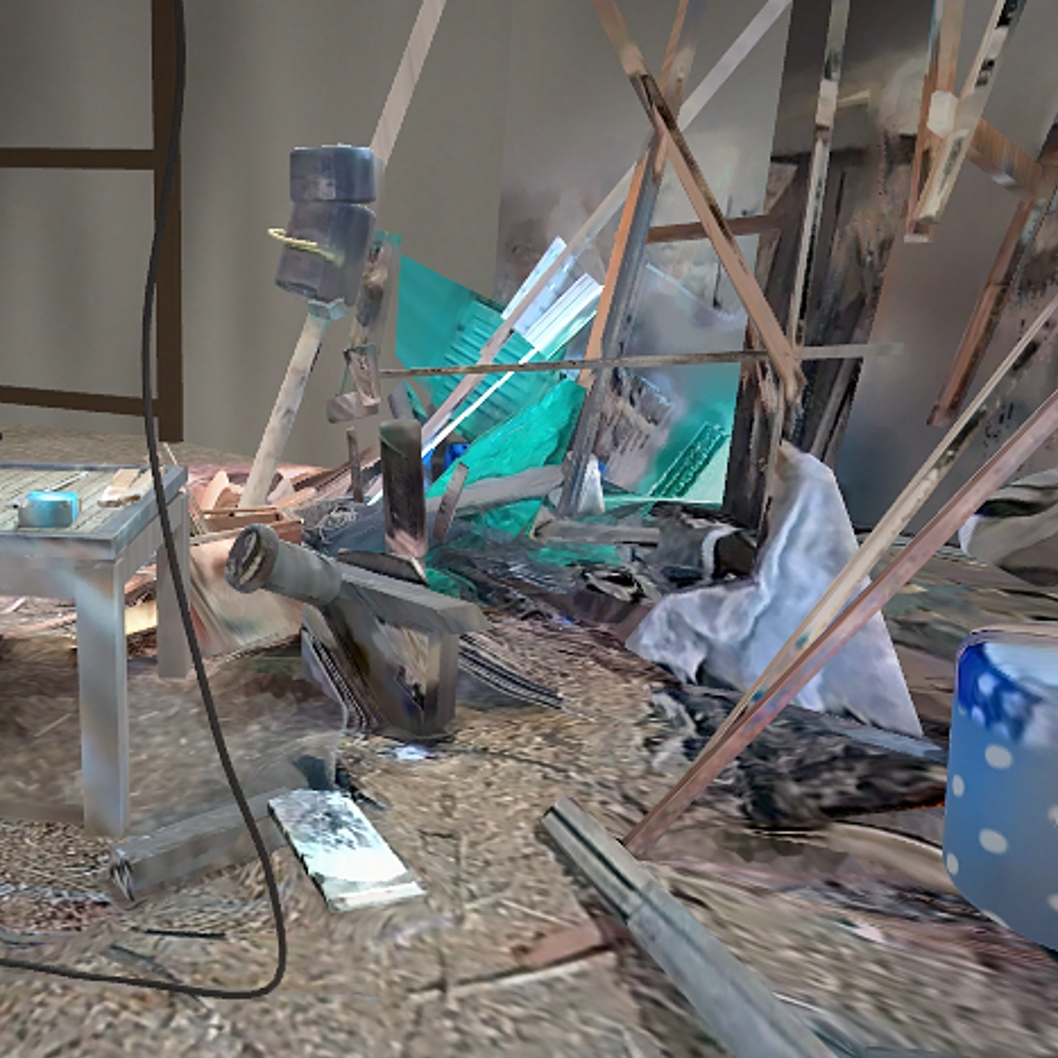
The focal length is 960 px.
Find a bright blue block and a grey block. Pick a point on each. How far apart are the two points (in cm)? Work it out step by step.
Bright blue block: at (66, 504), depth ≈ 104.7 cm
Grey block: at (211, 846), depth ≈ 101.6 cm
Gap in the image plane ≈ 39.7 cm
Depth gap = 104.7 - 101.6 = 3.1 cm
Straight-line distance = √(gap in the image plane² + depth gap²) = √(39.7² + 3.1²) = 39.8 cm
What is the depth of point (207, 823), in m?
1.038
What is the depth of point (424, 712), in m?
1.259
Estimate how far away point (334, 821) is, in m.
1.041
